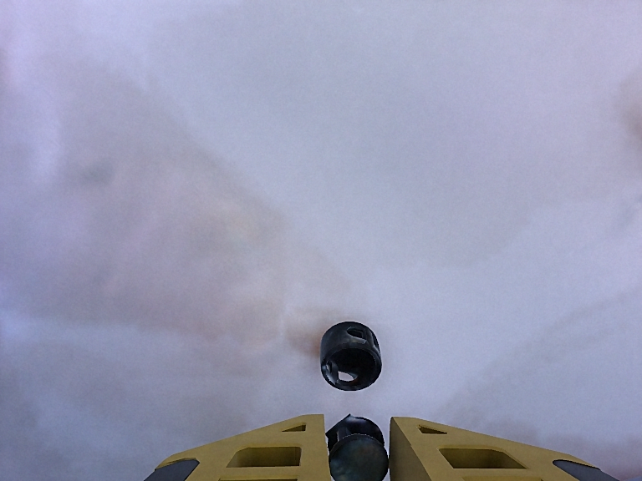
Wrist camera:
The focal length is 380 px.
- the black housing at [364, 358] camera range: 11.0 centimeters
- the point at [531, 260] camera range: 9.9 centimeters
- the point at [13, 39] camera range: 7.8 centimeters
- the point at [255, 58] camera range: 8.0 centimeters
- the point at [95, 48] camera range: 7.9 centimeters
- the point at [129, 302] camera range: 10.3 centimeters
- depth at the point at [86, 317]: 10.5 centimeters
